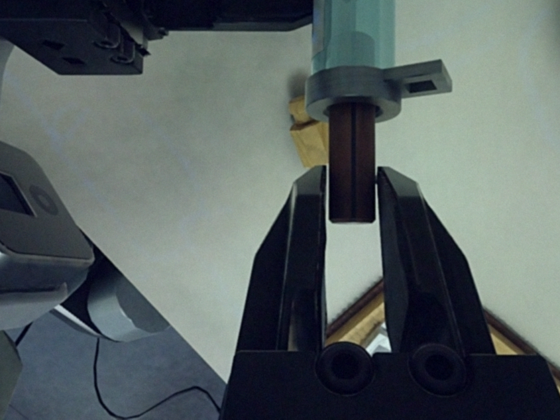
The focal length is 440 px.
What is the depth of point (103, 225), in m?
0.27
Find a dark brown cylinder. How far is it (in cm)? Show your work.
Position in the image: (342, 203)
Edge pixels: (328, 163), (375, 163)
Apparent span = 375 - 328 = 47 px
Physical span: about 1.3 cm
Distance = focal length * physical span / apparent span = 440 * 1.3 / 47 = 12.2 cm
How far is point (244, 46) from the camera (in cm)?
22.5
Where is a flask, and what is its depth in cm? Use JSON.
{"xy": [356, 22], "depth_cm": 11.3}
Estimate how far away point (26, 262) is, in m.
0.10
